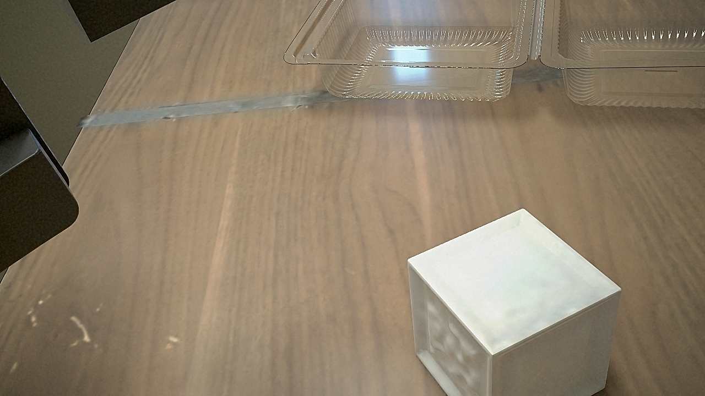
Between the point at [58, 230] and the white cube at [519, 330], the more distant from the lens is the white cube at [519, 330].
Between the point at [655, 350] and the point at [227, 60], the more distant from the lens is the point at [227, 60].
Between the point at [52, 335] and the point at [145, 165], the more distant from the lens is the point at [145, 165].
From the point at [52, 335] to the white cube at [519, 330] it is 21 cm.
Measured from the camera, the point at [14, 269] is 36 cm away.
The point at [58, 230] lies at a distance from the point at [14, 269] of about 24 cm.
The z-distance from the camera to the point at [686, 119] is 40 cm.
